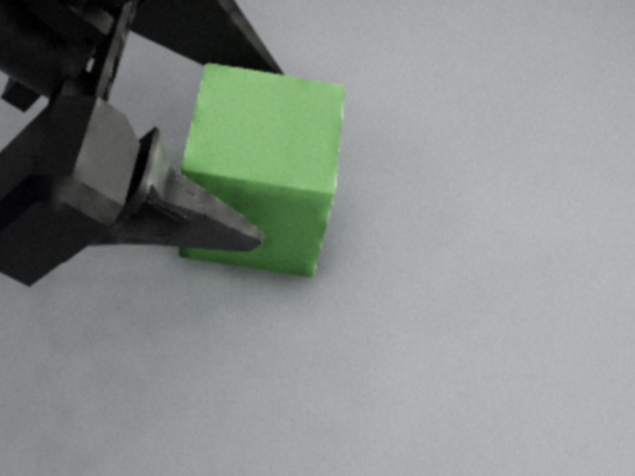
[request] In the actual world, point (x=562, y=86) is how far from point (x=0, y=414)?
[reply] about 336 mm
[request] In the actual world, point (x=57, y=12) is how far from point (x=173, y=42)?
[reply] about 109 mm
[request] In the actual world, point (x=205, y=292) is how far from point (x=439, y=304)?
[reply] about 104 mm
